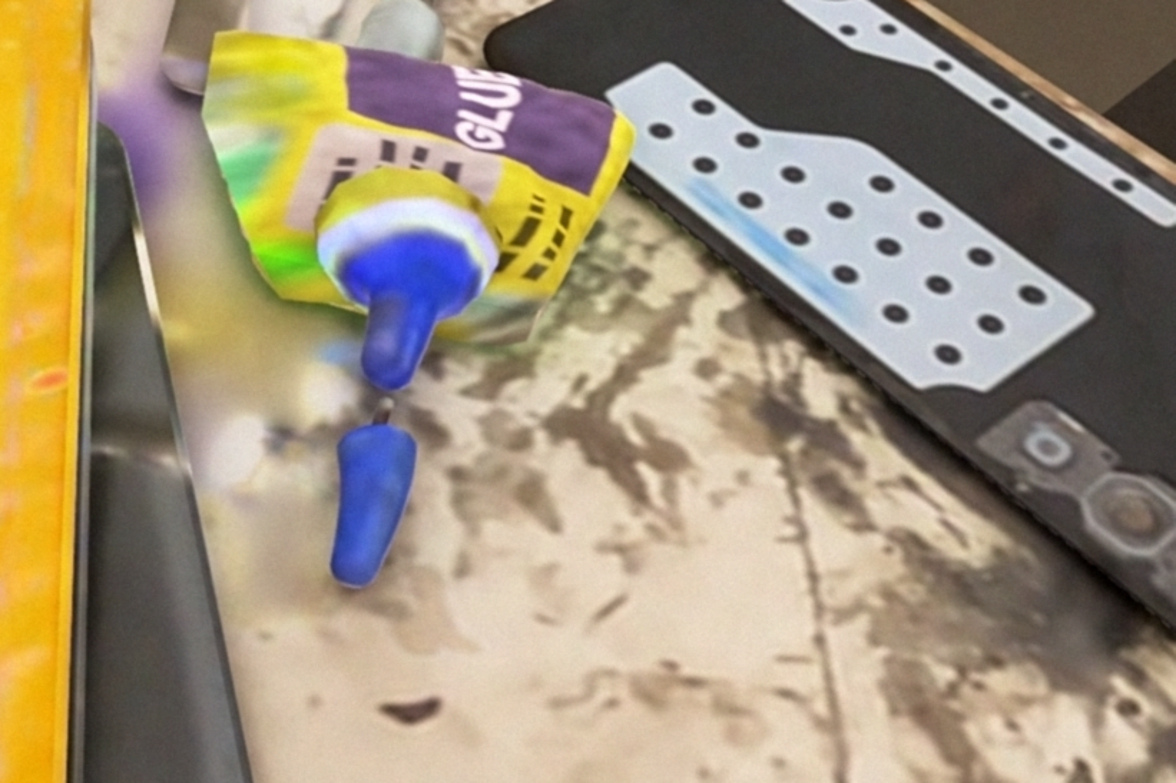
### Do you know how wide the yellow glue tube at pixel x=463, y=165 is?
5.1 centimetres

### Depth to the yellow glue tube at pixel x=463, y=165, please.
21.7 centimetres

